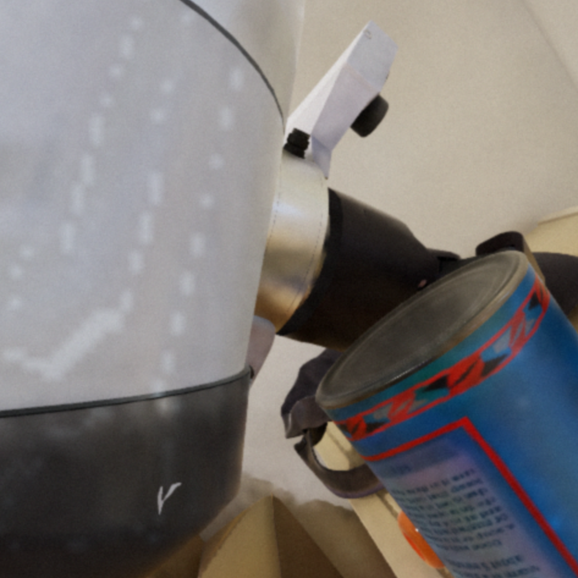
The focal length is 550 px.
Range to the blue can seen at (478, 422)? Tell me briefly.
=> Estimated at 13.0 cm.
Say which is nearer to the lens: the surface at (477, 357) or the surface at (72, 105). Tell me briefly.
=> That's the surface at (72, 105).
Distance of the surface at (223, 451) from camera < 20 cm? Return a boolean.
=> true
